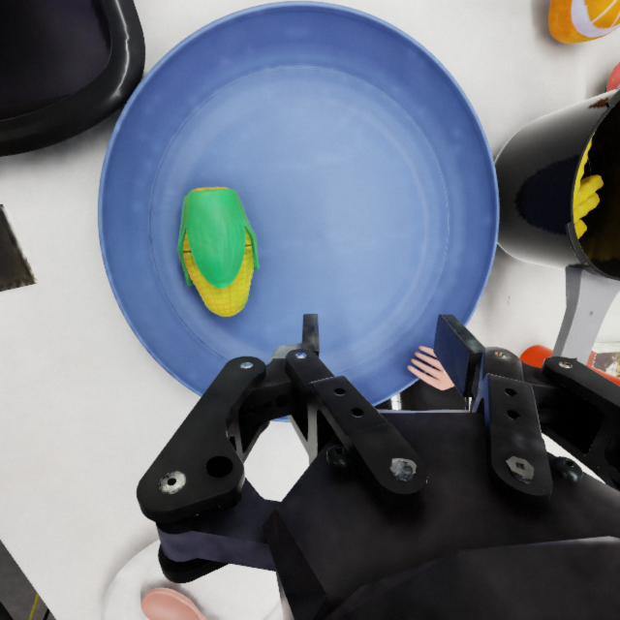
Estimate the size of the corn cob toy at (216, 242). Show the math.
True size ≈ 7.5 cm
Endpoints: (211, 187), (223, 316)
Apparent size = √((223 − 211)² + (316 − 187)²) = 130 px
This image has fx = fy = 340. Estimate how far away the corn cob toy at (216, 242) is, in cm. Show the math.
Distance = focal length × true size ÷ apparent size = 340 × 7.5 ÷ 130 = 19.6 cm
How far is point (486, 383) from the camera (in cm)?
10.3
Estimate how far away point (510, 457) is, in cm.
7.7
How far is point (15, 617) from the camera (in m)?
1.150
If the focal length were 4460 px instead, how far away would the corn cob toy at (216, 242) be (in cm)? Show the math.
Distance = focal length × true size ÷ apparent size = 4460 × 7.5 ÷ 130 = 257.3 cm
